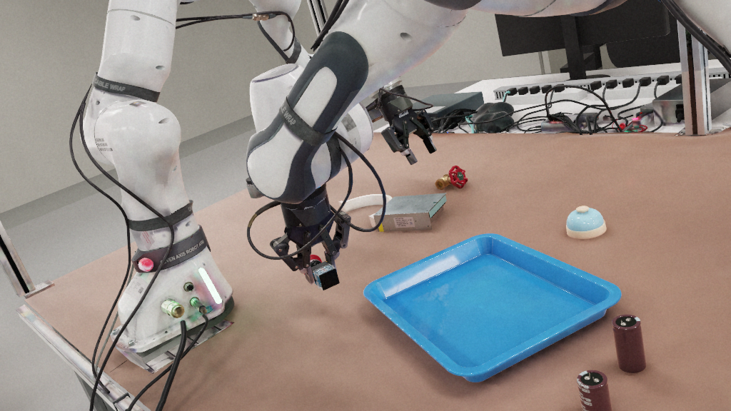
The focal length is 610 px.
Is the electrolytic capacitor at (631, 332) or the blue bell at (582, 217) the nearer one? electrolytic capacitor
Depth estimate for the spot at (382, 259), please. Answer in cm. Number only. 116.3
How far is the electrolytic capacitor at (631, 332) located from the small maroon cylinder at (595, 399)? Answer in cm. Number only. 9.5
Find the depth of the small maroon cylinder at (595, 399). Answer in cm. Number only. 62.6
Guess how far the silver metal box at (416, 206) is from the lens. Answer in cm. Number only. 126.7
how far away is the brass valve at (439, 183) from the camera in this shot
Answer in cm. Number only. 144.9
From where this photo was taken, how far away is the spot at (11, 269)? Answer in cm. Number only. 148.2
Note to self: check how much farther the spot at (277, 203) is from the camera than the spot at (351, 150). Answer in cm. Number only. 13.2
